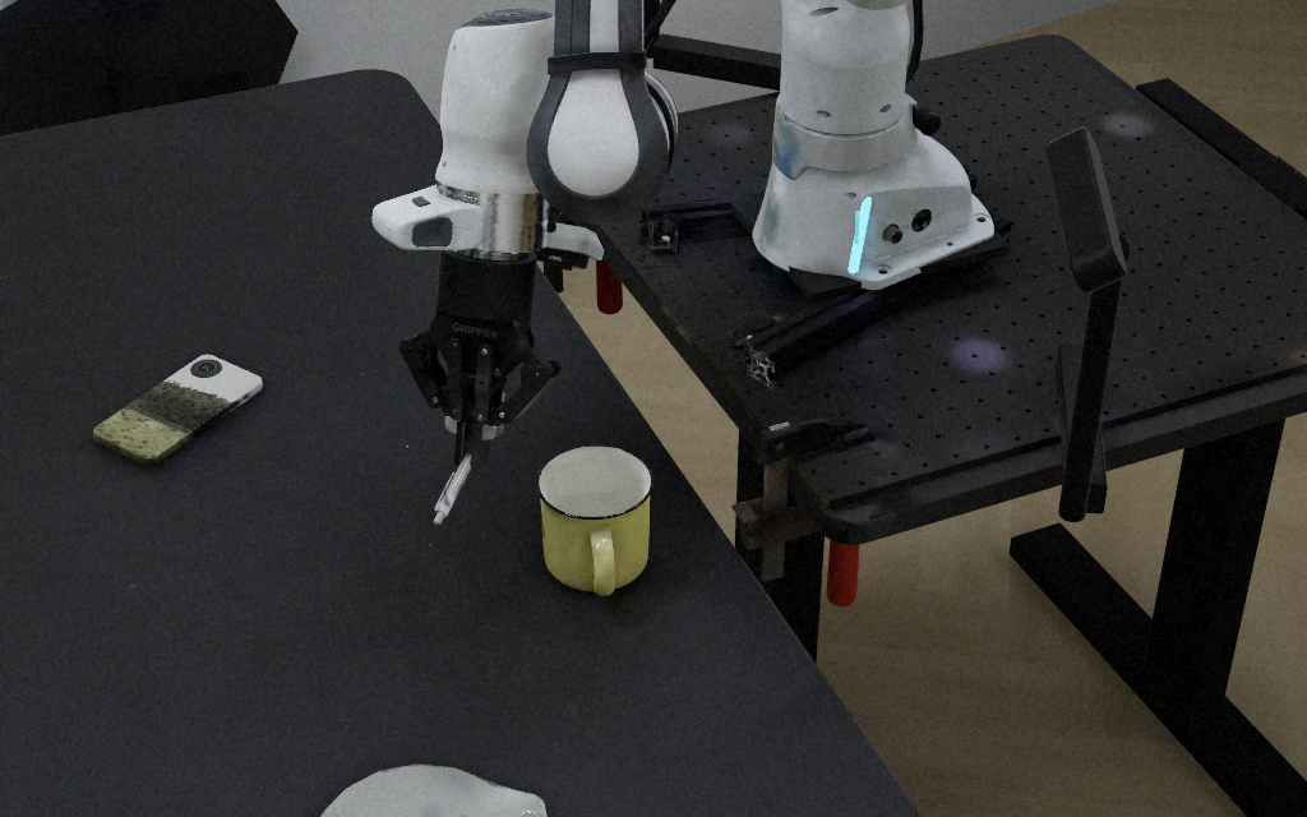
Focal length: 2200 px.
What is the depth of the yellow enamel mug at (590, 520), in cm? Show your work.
Physical size ~ 8.8 cm
Edges: (541, 520), (649, 520)
Apparent size = 649 - 541 = 108 px
Depth = focal length * physical size / apparent size = 2200 * 8.8 / 108 = 179.3 cm
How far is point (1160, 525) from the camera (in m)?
3.023
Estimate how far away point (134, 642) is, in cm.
174.5
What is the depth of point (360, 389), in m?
2.020
